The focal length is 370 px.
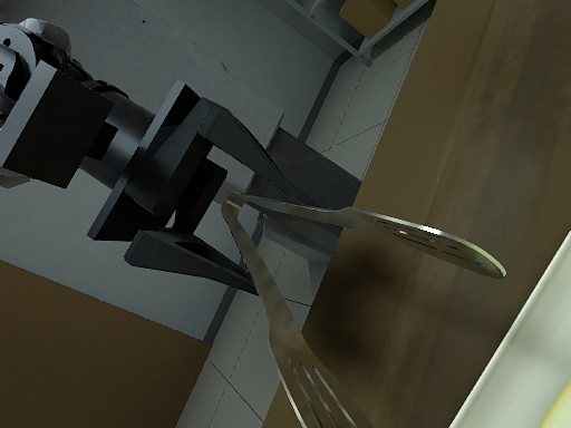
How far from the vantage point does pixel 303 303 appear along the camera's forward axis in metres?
1.921

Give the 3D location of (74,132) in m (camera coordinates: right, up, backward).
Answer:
(-0.086, 0.033, -0.152)

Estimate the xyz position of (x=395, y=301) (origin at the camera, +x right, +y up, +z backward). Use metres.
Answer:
(0.078, -0.062, -0.264)

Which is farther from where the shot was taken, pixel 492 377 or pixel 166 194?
pixel 166 194

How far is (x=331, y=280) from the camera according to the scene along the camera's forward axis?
35.0cm

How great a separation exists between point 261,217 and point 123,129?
757mm

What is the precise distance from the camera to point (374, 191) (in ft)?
1.194

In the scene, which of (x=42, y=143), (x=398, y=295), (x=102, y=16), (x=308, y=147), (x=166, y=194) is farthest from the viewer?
(x=308, y=147)

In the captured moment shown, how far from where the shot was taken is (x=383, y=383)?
237 millimetres

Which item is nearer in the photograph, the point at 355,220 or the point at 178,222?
the point at 355,220

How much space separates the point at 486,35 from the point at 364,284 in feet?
0.801

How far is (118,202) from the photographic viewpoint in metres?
0.212

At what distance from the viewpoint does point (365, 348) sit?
0.876 ft

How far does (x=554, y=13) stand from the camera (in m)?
0.268

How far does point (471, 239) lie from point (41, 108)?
0.234 meters

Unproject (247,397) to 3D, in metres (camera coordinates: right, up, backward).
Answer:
(-0.201, -0.956, -1.951)

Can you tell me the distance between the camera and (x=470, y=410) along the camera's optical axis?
17.3 centimetres

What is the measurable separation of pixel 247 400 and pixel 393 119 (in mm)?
1892

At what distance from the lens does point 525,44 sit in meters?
0.279

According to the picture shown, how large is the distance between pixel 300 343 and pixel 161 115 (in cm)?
14.3

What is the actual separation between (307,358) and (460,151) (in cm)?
20.3

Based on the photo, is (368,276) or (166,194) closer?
(166,194)

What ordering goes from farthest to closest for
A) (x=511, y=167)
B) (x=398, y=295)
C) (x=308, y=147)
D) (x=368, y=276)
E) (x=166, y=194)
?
(x=308, y=147), (x=368, y=276), (x=398, y=295), (x=511, y=167), (x=166, y=194)
